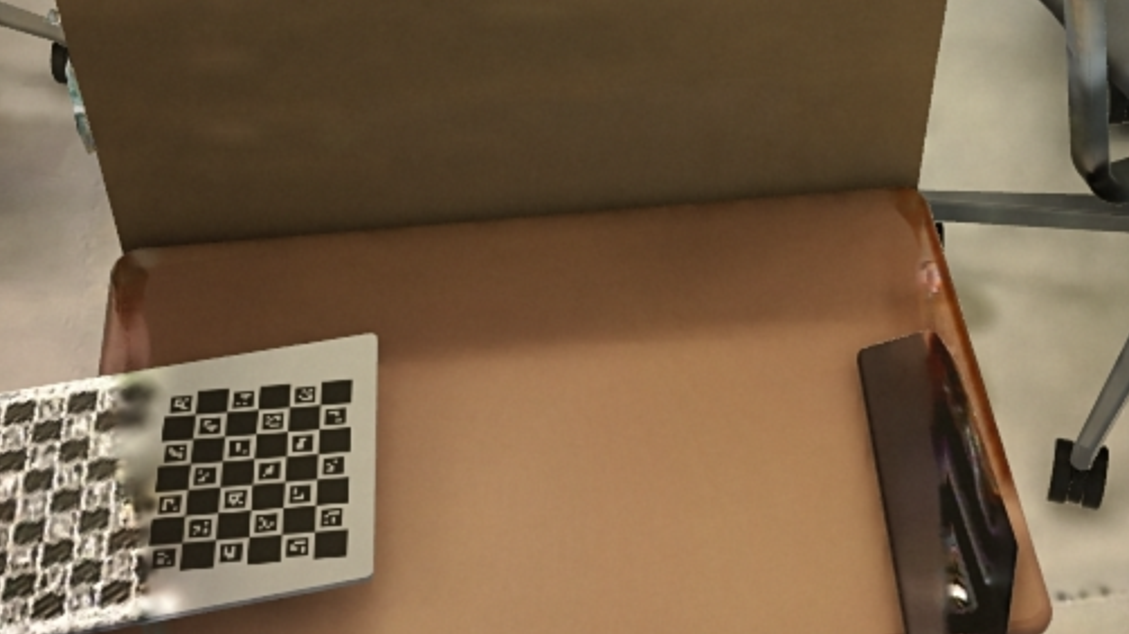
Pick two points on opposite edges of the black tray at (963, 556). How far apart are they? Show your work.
True size ≈ 7.8 cm
Opposite edges: (881, 498), (995, 478)
Apparent size = √((995 − 881)² + (498 − 478)²) = 116 px
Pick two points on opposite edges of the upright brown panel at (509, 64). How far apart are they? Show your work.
True size ≈ 60.9 cm
Opposite edges: (69, 91), (939, 39)
Apparent size = √((939 − 69)² + (91 − 39)²) = 872 px
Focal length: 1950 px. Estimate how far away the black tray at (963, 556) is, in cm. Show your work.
Depth = focal length × true size ÷ apparent size = 1950 × 7.8 ÷ 116 = 131.1 cm
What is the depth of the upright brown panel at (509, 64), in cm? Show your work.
Depth = focal length × true size ÷ apparent size = 1950 × 60.9 ÷ 872 = 136.2 cm
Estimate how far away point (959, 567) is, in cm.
124.0
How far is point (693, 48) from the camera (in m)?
1.386
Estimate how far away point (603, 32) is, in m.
1.362
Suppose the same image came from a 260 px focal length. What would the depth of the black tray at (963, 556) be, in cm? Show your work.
Depth = focal length × true size ÷ apparent size = 260 × 7.8 ÷ 116 = 17.5 cm
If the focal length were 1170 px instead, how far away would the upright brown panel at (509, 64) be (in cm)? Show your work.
Depth = focal length × true size ÷ apparent size = 1170 × 60.9 ÷ 872 = 81.7 cm
